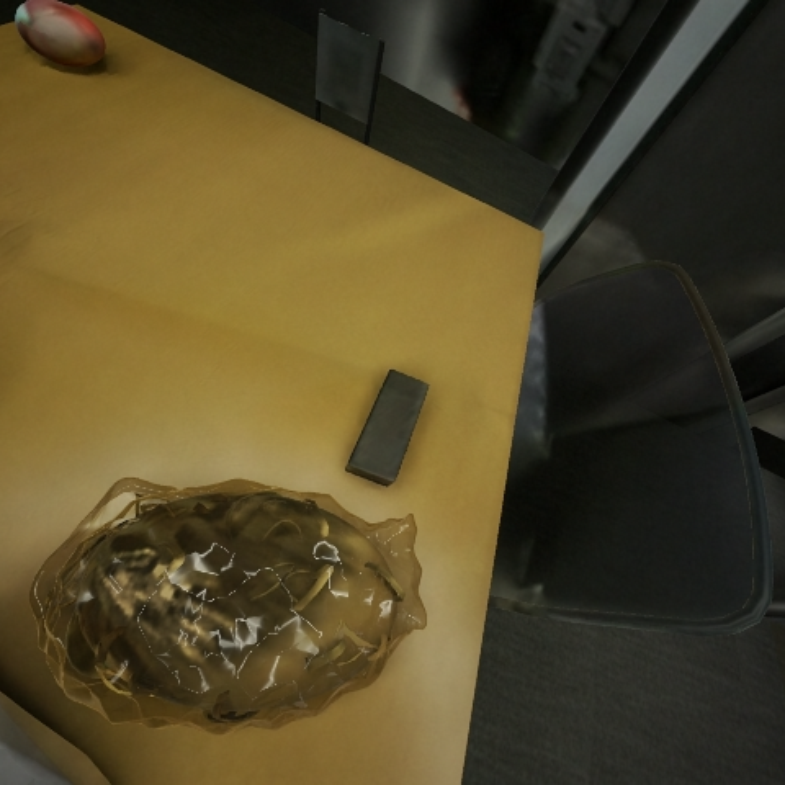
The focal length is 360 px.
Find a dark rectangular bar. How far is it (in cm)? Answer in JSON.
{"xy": [372, 455], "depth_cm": 36.5}
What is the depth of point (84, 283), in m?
0.389
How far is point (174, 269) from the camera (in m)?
0.430
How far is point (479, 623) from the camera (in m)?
0.347
